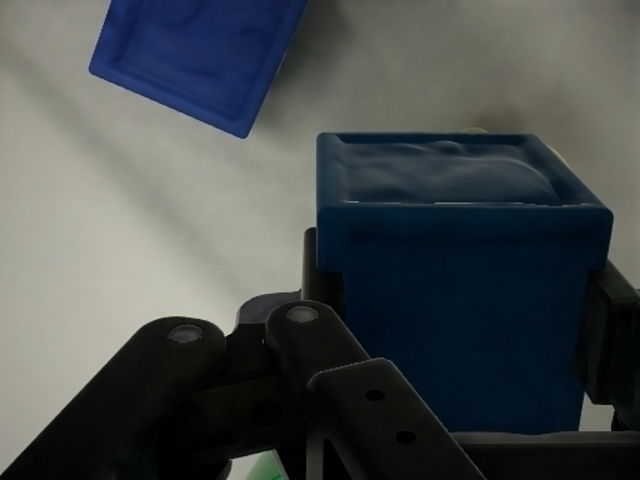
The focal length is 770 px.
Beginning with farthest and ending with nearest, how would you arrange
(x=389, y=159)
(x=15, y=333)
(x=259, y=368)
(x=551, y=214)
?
(x=15, y=333) > (x=389, y=159) > (x=551, y=214) > (x=259, y=368)

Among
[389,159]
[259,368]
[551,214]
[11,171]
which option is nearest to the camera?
[259,368]

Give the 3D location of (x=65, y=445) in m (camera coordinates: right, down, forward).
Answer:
(-0.031, 0.025, 0.092)

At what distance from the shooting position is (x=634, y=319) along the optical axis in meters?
0.125

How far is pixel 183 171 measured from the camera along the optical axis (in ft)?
1.026

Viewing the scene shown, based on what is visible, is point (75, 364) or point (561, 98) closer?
point (561, 98)

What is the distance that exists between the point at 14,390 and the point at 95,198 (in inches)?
4.22

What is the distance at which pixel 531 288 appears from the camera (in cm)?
14.8

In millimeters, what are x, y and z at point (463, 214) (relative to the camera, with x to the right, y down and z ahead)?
(26, -5, 139)

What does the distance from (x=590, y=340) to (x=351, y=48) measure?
180 mm

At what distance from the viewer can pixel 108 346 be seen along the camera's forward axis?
34.6 cm

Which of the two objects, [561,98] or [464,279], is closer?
[464,279]

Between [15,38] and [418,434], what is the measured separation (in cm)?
25.9

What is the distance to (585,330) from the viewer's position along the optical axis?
0.475 feet

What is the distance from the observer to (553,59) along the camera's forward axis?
0.294 m

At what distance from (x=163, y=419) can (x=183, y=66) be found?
16.1 cm

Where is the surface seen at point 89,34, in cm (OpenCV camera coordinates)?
(-8.7, -7.8, 29.0)

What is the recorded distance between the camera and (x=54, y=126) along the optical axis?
30.5cm

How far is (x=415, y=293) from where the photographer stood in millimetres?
148

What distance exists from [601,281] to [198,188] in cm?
20.6

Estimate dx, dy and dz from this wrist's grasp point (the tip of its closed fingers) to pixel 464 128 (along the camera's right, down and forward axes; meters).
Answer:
(0.031, -0.049, 0.133)

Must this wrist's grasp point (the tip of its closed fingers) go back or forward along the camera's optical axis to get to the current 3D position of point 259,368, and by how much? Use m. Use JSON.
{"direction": "back", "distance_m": 0.053}

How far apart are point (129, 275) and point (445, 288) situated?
0.212m

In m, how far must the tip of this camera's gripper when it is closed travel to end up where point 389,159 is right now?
0.025

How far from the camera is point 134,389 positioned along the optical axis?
0.103 meters

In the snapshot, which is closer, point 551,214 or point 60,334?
point 551,214

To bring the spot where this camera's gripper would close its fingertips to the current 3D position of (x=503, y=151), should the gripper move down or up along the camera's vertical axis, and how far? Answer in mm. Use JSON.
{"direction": "up", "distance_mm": 25}
